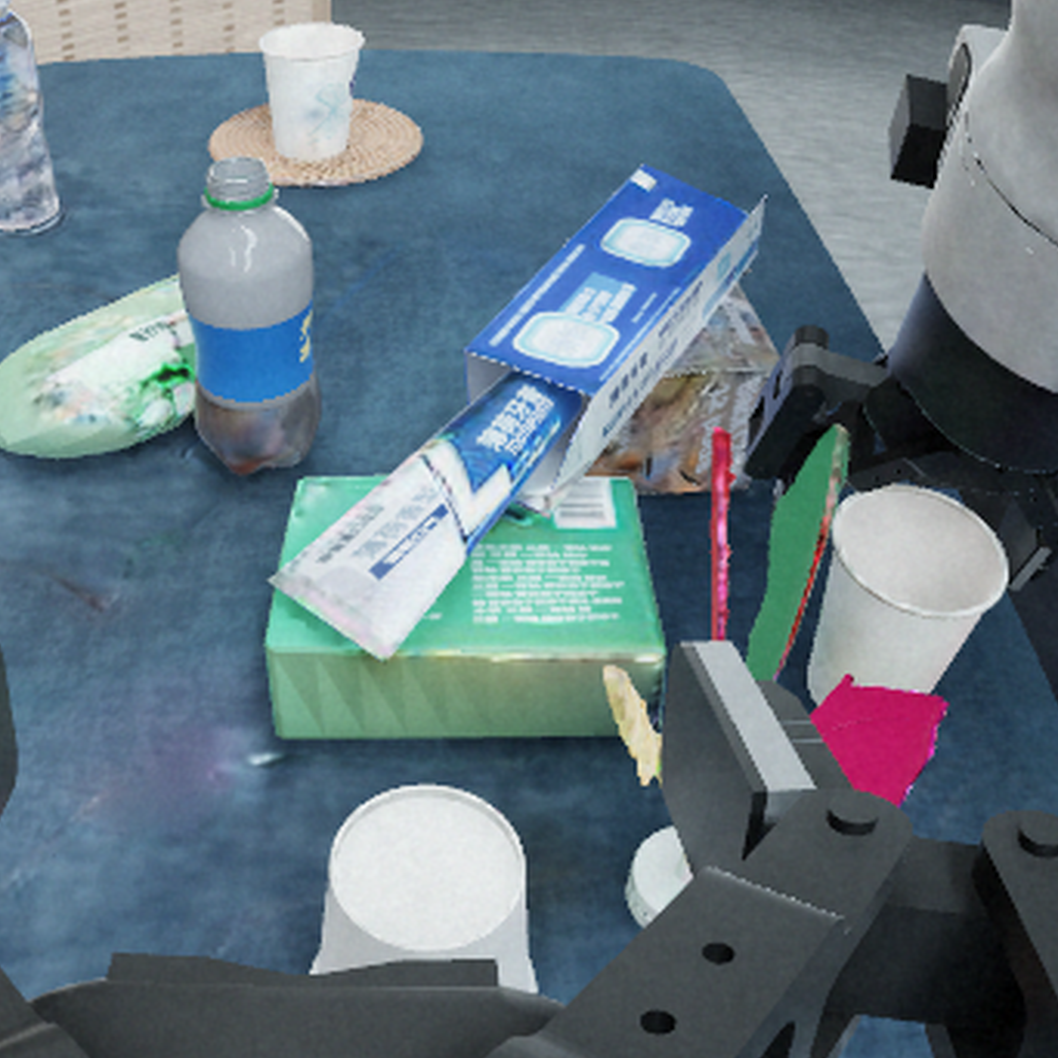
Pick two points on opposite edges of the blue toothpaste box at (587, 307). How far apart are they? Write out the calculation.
True size ~ 7.0 cm
Edges: (541, 269), (664, 369)
Size in the image = sqrt((664 - 541)**2 + (369 - 269)**2) = 159 px
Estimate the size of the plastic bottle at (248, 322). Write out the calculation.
True size ~ 14.7 cm
Edges: (238, 157), (258, 469)
Size in the image = sqrt((258 - 238)**2 + (469 - 157)**2) = 313 px
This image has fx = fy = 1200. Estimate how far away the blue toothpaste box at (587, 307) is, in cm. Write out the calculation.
Depth = focal length * true size / size in the image = 1200 * 7.0 / 159 = 52.8 cm
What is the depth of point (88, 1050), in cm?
7.9
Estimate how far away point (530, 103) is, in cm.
92.0
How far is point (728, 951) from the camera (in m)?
0.08
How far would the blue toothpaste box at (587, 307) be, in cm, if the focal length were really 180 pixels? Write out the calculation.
Depth = focal length * true size / size in the image = 180 * 7.0 / 159 = 7.9 cm
